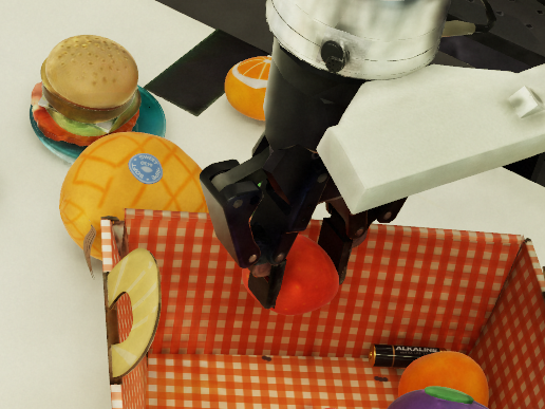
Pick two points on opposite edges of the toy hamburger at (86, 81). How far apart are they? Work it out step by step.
True size ≈ 7.9 cm
Edge pixels: (86, 34), (86, 145)
Size in the image = 145 − 34 = 111 px
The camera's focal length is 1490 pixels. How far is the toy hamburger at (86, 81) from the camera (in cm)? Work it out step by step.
Depth = focal length × true size / size in the image = 1490 × 7.9 / 111 = 106.0 cm
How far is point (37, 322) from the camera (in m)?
0.93
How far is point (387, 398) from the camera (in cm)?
92.1
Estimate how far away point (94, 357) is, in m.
0.92
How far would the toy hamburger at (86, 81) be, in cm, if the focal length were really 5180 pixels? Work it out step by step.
Depth = focal length × true size / size in the image = 5180 × 7.9 / 111 = 368.7 cm
